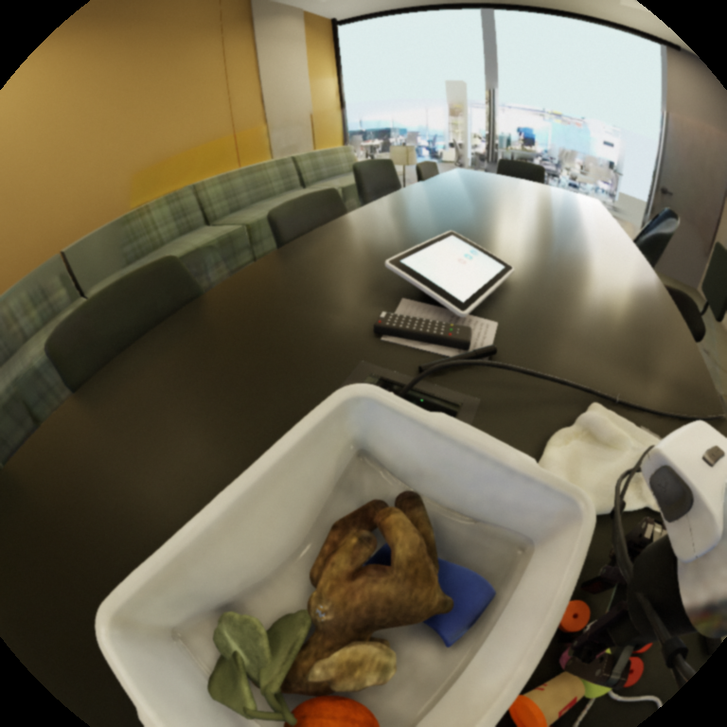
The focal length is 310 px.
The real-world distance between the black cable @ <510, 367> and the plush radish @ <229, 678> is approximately 46.0cm.
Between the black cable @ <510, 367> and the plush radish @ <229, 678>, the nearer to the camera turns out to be the plush radish.
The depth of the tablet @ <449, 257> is 62.3cm.
